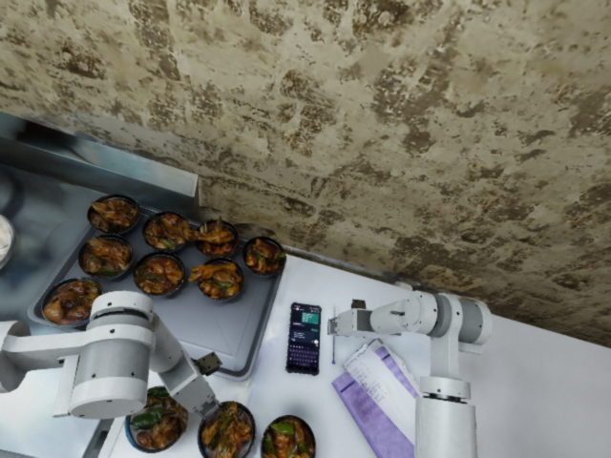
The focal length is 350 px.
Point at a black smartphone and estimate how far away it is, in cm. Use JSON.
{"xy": [309, 334], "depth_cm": 82.5}
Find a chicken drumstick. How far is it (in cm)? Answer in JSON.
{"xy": [212, 237], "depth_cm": 83.3}
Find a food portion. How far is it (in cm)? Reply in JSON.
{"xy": [226, 437], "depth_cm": 65.0}
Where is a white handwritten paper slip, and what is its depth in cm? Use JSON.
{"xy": [399, 414], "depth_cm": 76.4}
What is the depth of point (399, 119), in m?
0.601
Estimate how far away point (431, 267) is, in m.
0.967
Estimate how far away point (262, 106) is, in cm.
63.5
